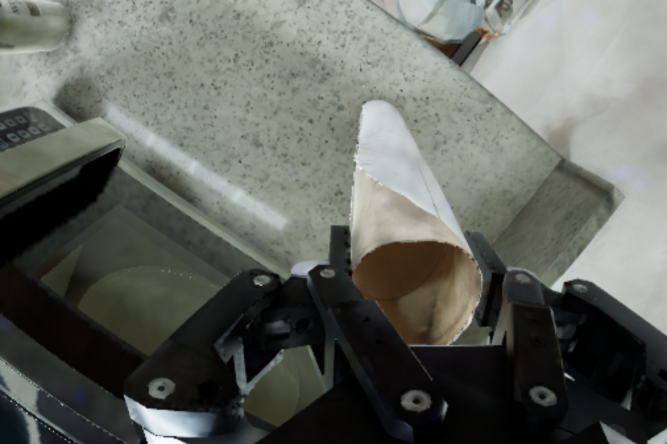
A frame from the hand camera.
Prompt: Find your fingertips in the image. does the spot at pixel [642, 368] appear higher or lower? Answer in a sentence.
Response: The spot at pixel [642, 368] is lower in the image.

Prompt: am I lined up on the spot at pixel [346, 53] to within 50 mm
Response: Nope.

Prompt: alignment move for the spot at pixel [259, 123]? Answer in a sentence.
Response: For the TCP to aim directly at the spot at pixel [259, 123], the required in-plane correction is 104 mm to the left and 14 mm up.

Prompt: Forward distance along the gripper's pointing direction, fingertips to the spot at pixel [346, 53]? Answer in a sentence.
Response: Along the tool axis, the spot at pixel [346, 53] sits beyond the tool tip by 245 mm.

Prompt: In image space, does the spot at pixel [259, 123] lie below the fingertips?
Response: Nope.

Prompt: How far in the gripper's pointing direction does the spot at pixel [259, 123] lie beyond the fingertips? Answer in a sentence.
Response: The fingertips would draw even with the spot at pixel [259, 123] after a forward move of 245 mm.

